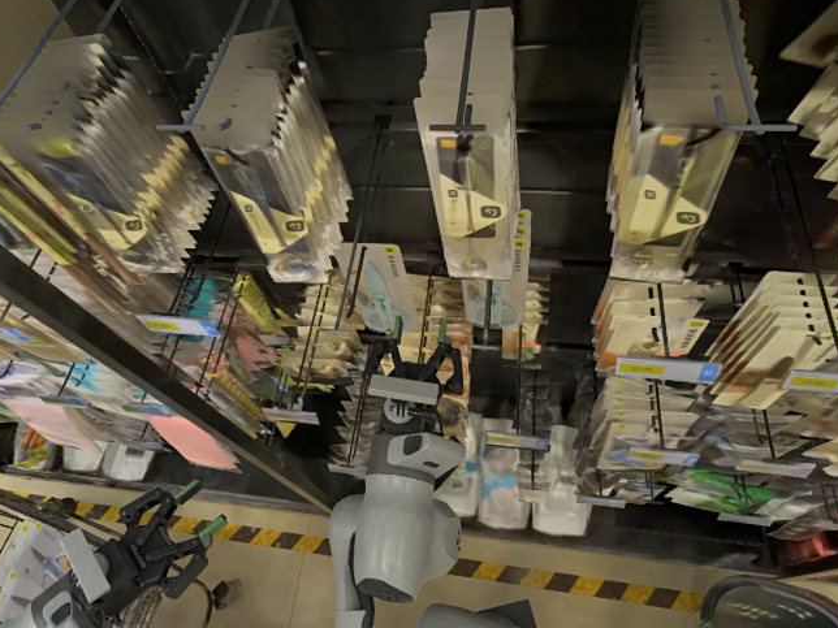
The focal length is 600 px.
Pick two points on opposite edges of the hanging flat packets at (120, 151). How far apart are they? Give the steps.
Actual size ≈ 14.3 cm
Edge pixels: (66, 208), (161, 110)
Size in the image = sqrt((161 - 66)^2 + (208 - 110)^2) = 136 px
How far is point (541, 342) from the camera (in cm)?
116.7
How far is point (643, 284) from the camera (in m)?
0.713
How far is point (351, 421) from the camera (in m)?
1.511
